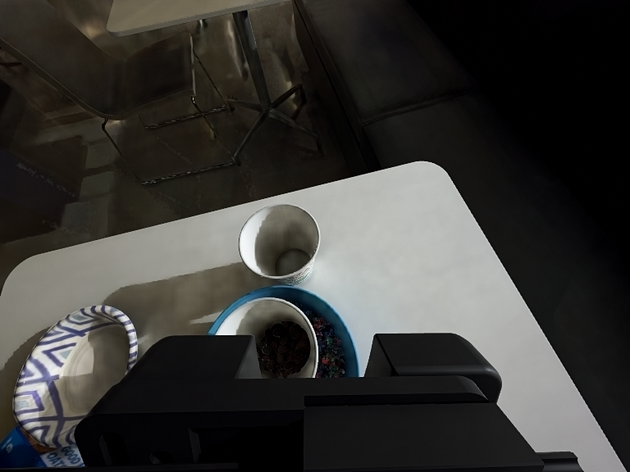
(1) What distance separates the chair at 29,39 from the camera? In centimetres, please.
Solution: It's about 86.6cm away.
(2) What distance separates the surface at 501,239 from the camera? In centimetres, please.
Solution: It's about 60.8cm away.
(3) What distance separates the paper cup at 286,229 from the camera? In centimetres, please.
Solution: It's about 31.2cm away.
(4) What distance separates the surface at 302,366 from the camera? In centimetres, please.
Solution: It's about 27.2cm away.
